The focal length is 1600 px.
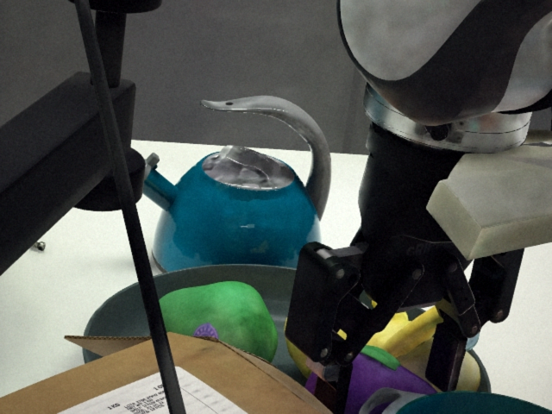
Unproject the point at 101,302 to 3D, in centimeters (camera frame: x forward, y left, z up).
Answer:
(109.1, 11.9, -6.5)

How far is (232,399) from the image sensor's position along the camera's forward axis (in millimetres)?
754

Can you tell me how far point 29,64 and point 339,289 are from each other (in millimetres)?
1026

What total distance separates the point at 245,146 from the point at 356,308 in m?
1.041

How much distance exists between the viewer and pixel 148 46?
1813mm

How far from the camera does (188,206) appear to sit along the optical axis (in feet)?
3.685

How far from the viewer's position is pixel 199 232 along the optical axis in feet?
3.655

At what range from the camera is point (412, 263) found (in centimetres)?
85.4

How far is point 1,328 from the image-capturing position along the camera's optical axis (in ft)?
3.416

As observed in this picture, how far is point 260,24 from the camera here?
6.014 feet

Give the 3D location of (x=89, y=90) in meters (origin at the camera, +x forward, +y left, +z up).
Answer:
(0.519, 0.060, 0.038)

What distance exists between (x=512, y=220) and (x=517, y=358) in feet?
1.187

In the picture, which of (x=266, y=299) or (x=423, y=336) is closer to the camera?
(x=423, y=336)

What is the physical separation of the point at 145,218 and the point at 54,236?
0.264ft

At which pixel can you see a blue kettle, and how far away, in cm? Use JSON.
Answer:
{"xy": [257, 224], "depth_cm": 111.0}

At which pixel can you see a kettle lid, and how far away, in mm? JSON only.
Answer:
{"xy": [257, 173], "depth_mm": 1129}

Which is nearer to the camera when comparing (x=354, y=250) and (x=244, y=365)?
(x=244, y=365)

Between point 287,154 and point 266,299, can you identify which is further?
point 287,154

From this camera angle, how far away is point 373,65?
67.6cm
